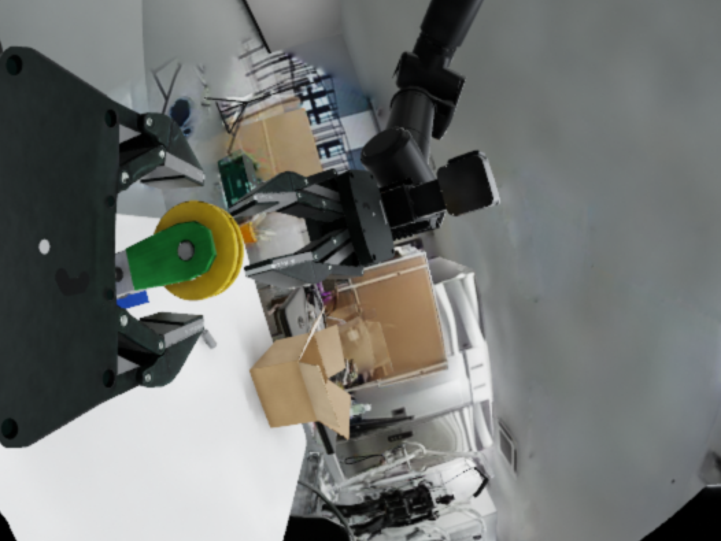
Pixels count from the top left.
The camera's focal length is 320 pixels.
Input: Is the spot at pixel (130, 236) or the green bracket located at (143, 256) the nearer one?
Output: The green bracket located at (143, 256)
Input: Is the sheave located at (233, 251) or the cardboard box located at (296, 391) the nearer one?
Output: The sheave
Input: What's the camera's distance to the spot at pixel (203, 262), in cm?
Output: 15.4 centimeters
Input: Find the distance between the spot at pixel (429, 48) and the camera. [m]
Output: 0.474 meters
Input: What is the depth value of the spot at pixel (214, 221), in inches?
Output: 6.2 inches
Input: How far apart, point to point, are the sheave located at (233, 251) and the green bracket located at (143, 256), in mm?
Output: 57 millimeters
